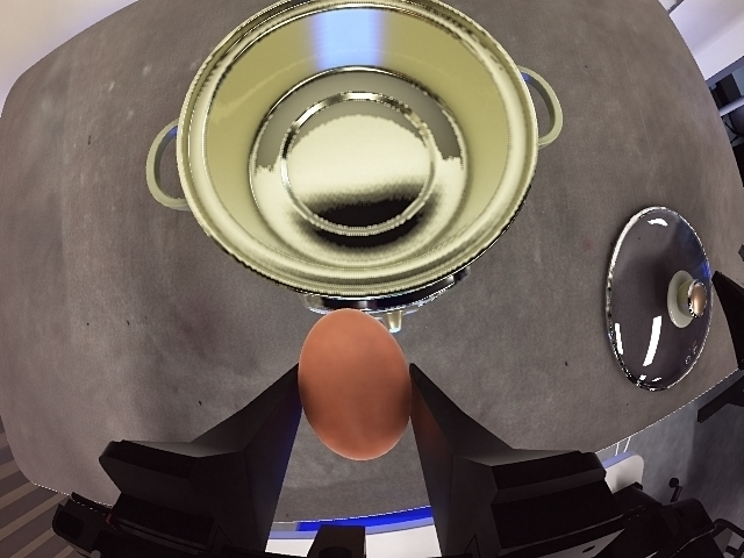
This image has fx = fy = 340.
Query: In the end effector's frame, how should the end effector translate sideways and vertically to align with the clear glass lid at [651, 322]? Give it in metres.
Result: right: 0.329, down: 0.073
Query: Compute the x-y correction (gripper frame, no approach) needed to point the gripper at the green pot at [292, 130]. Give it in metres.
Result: left: 0.066, up: 0.103
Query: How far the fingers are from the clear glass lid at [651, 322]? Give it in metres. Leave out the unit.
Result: 0.367
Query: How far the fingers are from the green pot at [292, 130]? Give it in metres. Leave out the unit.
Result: 0.237
